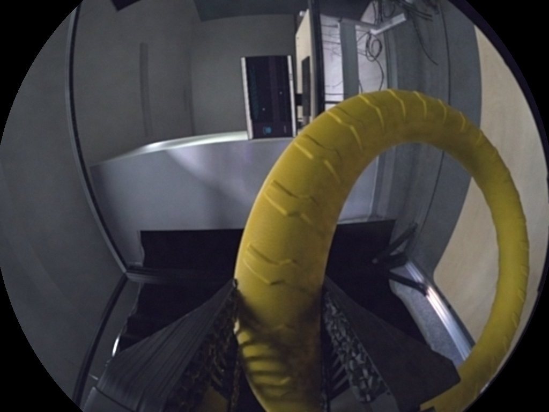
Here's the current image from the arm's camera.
what's the real distance the spot at pixel column 280, row 255 to the yellow ring @ column 271, row 359
[inches] Use a full sentence.
Taking depth into account, the spot at pixel column 280, row 255 and the yellow ring @ column 271, row 359 are 1.7 inches apart.
How much distance separates the camera from the yellow ring @ column 271, row 359? [inches] Use a full sentence.
The range from the camera to the yellow ring @ column 271, row 359 is 2.3 inches.
From this vantage point, how far off is the spot at pixel column 134, row 272? [inches] Use a full sentence.
The spot at pixel column 134, row 272 lies at roughly 41.6 inches from the camera.
Find the distance between the spot at pixel column 280, row 255 and the camera. [inches] Use a full sentence.
The picture puts the spot at pixel column 280, row 255 at a depth of 2.7 inches.
The spot at pixel column 460, row 168 is how far from the camera? [inches] Use a full sentence.
The spot at pixel column 460, row 168 is at a depth of 26.9 inches.
